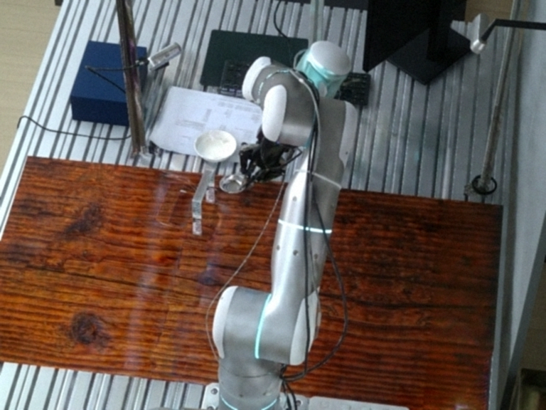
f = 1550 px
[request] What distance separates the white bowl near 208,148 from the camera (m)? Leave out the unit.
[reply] 3.75
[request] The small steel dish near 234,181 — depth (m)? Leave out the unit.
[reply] 3.64
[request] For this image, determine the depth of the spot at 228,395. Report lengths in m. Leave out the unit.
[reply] 3.03
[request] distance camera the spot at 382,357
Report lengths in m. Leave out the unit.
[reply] 3.36
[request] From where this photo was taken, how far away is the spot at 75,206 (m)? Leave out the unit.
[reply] 3.63
